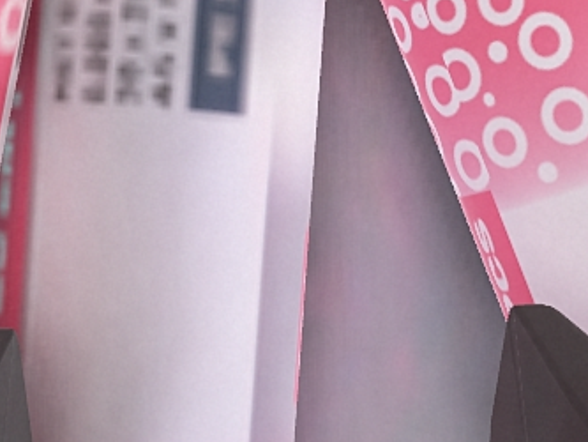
Operator: what is distance of the spot at (82, 200) to the camera
Answer in mm. Digits only.
Robot: 102
Operator: Tell me how far into the scene the spot at (156, 43) sits, measured from the camera. Answer in mm. Digits only.
Robot: 102
Operator: Check: the spot at (507, 43) nearer than 60 mm to camera?
Robot: no
Operator: how far between the spot at (507, 43) and the spot at (156, 43)
Answer in mm. Digits only.
Robot: 27
Operator: The spot at (258, 200) is how far from the spot at (188, 216) (mm)? Digits only.
Robot: 7
Operator: What's the range from the camera to the spot at (258, 200) (mm)? Digits only.
Robot: 106
Operator: Measure the spot at (82, 200) to the spot at (468, 182), straight line. Answer in mm. Digits only.
Robot: 33
